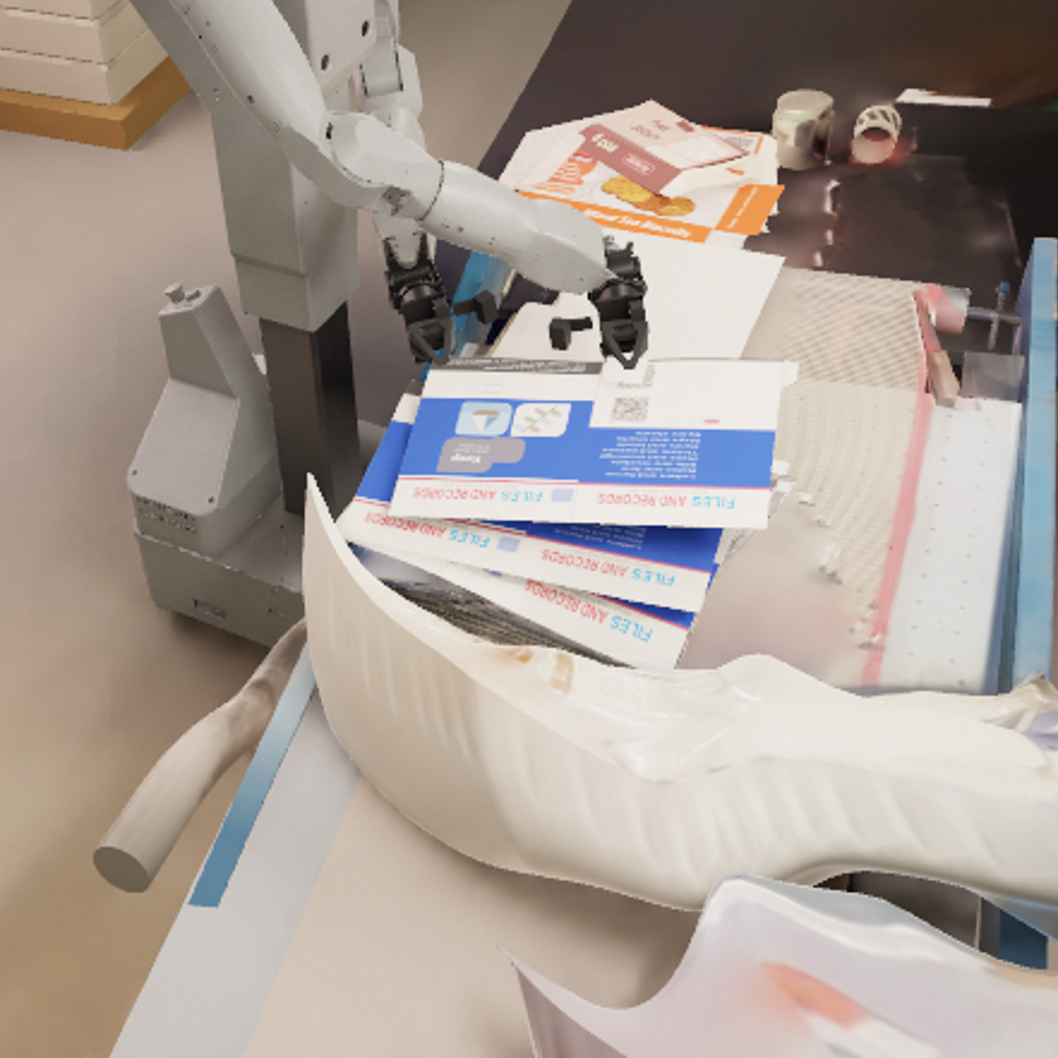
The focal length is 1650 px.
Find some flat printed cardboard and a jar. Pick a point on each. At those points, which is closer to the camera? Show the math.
Flat printed cardboard: pixel (663, 632), depth ≈ 211.7 cm
Jar: pixel (790, 125), depth ≈ 330.1 cm
Comparison: 211.7 < 330.1
Closer: flat printed cardboard
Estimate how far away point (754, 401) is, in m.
2.209
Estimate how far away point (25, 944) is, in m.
2.859
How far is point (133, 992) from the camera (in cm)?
277.2
